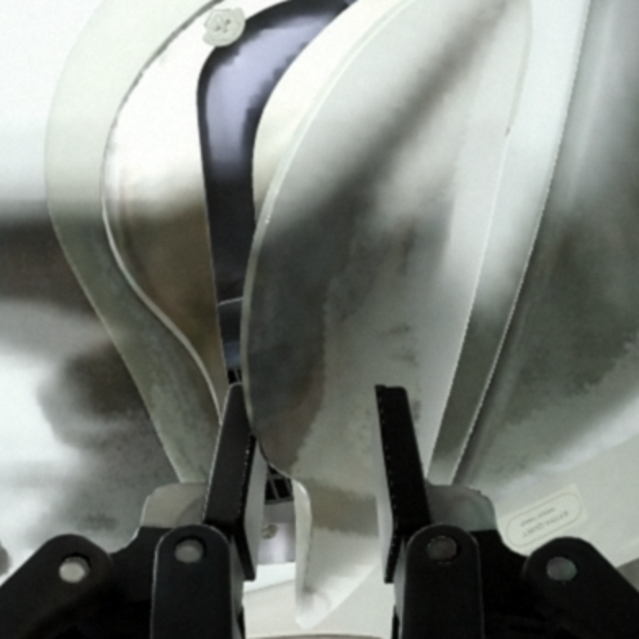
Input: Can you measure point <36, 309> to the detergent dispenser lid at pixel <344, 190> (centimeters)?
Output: 10.9 centimeters
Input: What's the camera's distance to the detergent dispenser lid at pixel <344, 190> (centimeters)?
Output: 10.2 centimeters
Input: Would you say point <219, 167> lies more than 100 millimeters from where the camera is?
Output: yes
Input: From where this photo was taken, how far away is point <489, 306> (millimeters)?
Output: 234 millimeters
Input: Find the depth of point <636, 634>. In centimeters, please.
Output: 7.2 centimeters
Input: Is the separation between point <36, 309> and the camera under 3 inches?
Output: no
